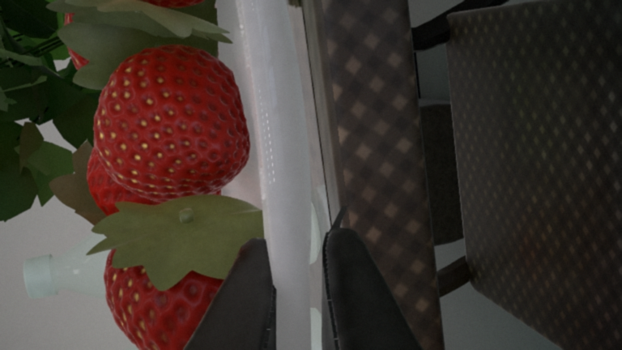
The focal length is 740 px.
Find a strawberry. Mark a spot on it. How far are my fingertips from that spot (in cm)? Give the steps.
Where the fingertips would meet: pixel (301, 265), depth ≈ 10.1 cm
Strawberry: pixel (142, 128), depth ≈ 13.6 cm
Forward = object depth − fingertip depth = 13.6 − 10.1 = 3.5 cm
Right of the fingertips ≈ -3.0 cm
Down from the fingertips ≈ -2.1 cm
Distance = √(forward² + right² + down²) = √(3.5² + (-3.0)² + (-2.1)²) = 5.1 cm
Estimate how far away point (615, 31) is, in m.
0.69
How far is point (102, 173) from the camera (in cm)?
17.7
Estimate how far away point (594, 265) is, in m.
0.80
